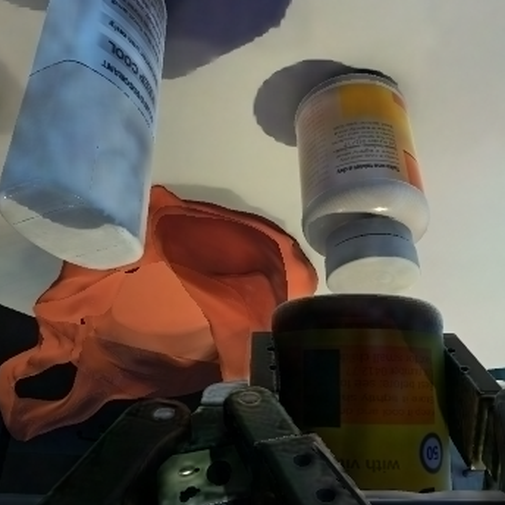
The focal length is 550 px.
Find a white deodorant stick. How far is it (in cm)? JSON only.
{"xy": [87, 6], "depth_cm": 17.5}
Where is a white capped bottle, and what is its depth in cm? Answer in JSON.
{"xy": [336, 166], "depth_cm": 23.4}
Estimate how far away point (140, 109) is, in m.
0.179
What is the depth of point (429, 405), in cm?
14.1
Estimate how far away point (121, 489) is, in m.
0.092
